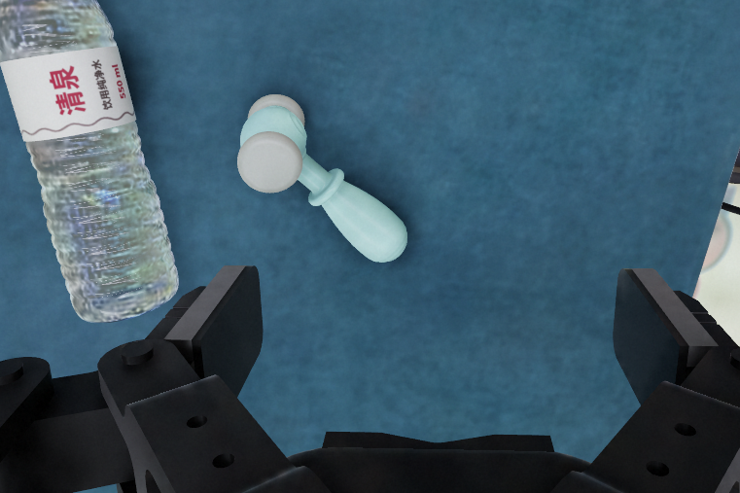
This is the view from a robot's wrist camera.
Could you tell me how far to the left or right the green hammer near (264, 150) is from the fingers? left 8.8 centimeters
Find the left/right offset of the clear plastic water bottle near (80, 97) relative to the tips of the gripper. left 19.4 centimeters
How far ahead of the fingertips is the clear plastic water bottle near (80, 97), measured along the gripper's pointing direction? about 20.3 centimeters
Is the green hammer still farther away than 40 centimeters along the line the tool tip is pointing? no
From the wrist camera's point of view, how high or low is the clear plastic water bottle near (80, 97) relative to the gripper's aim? up 1.9 centimeters
